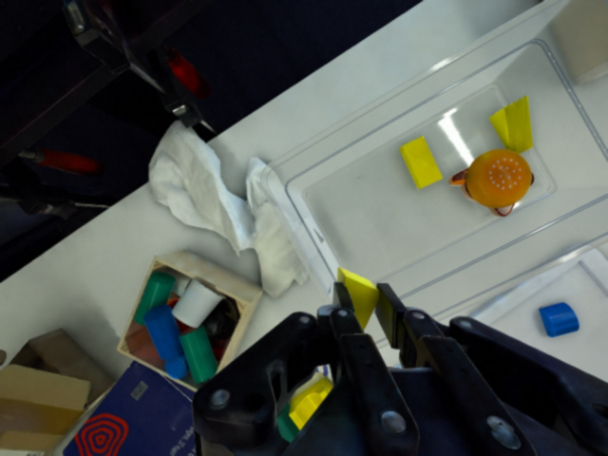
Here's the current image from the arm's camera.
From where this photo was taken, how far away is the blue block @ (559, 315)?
About 11.9 inches

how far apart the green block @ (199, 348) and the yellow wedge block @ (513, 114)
About 18.2 inches

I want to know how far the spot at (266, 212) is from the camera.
About 12.4 inches

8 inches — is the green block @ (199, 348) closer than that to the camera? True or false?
False

